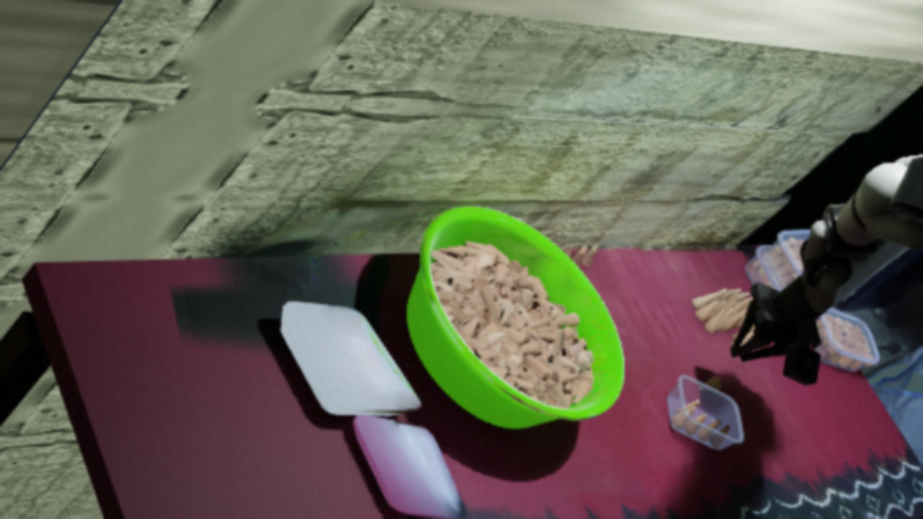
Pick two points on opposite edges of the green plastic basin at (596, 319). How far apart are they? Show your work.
Physical span ≈ 28.4 cm
Edge pixels: (422, 240), (596, 415)
Apparent span = √((596 - 422)² + (415 - 240)²) = 247 px
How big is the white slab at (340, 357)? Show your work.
Physical span ≈ 14.8 cm
Edge pixels: (304, 302), (378, 415)
Apparent span = √((378 - 304)² + (415 - 302)²) = 135 px
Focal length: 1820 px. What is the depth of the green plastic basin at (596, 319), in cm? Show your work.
Depth = focal length · physical span / apparent span = 1820 · 28.4 / 247 = 209.3 cm
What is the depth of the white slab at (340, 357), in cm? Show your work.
Depth = focal length · physical span / apparent span = 1820 · 14.8 / 135 = 199.5 cm
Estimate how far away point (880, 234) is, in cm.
201.3
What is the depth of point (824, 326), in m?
2.685
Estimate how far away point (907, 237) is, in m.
1.959
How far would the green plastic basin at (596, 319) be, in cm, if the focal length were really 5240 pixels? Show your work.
Depth = focal length · physical span / apparent span = 5240 · 28.4 / 247 = 602.5 cm
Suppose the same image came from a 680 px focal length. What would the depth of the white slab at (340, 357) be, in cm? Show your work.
Depth = focal length · physical span / apparent span = 680 · 14.8 / 135 = 74.5 cm
